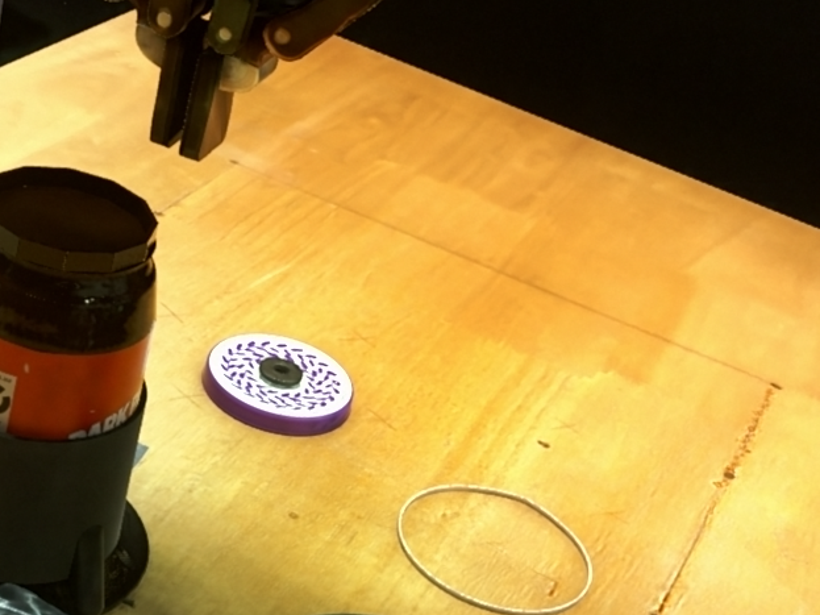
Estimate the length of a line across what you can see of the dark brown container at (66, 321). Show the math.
Physical span ≈ 9.4 cm
Edges: (22, 437), (80, 171)
Apparent span = √((80 − 22)² + (437 − 171)²) = 272 px
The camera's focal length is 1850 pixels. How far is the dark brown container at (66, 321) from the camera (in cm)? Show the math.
Depth = focal length × physical span / apparent span = 1850 × 9.4 / 272 = 63.9 cm
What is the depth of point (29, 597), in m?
0.628
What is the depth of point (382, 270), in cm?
92.5
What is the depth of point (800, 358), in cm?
94.9
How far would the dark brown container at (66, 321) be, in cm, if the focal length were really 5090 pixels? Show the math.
Depth = focal length × physical span / apparent span = 5090 × 9.4 / 272 = 175.9 cm
